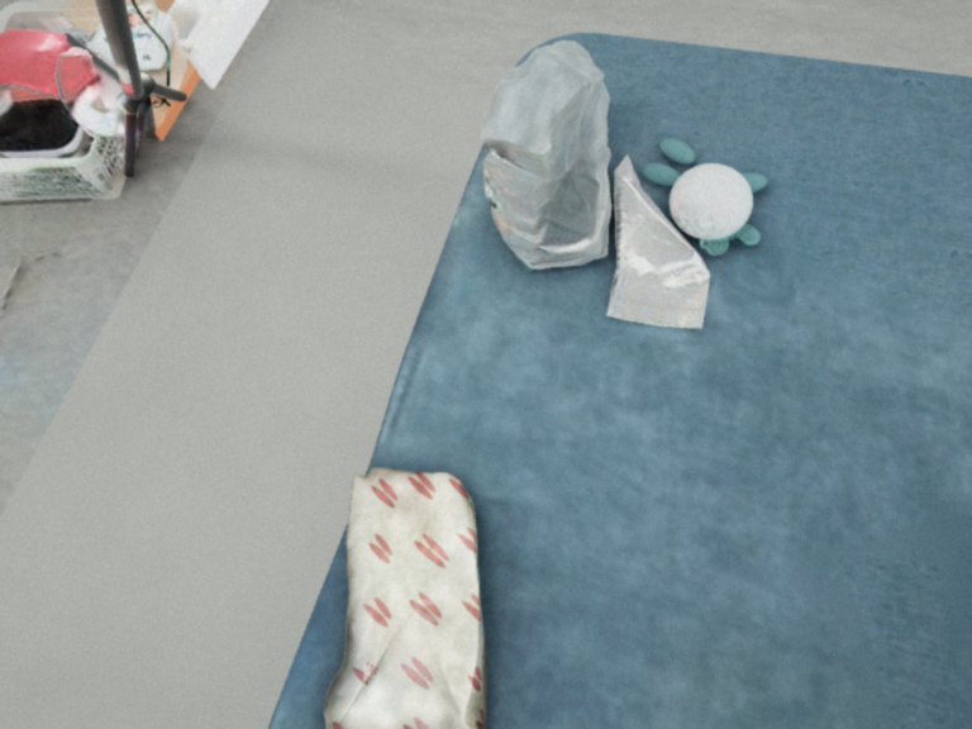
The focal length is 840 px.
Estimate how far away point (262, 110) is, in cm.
175.1
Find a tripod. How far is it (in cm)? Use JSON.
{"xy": [110, 17], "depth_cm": 97.8}
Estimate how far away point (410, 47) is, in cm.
179.3
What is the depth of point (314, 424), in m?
1.408
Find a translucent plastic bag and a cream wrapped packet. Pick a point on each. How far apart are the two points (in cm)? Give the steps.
Translucent plastic bag: at (565, 96), depth ~ 50.4 cm
Cream wrapped packet: at (400, 524), depth ~ 52.4 cm
Offset in the image plane ~ 27.8 cm
Depth offset = 52.4 - 50.4 = 2.0 cm
Total distance = sqrt(offset in the image plane**2 + depth offset**2) = sqrt(27.8**2 + 2.0**2) = 27.9 cm
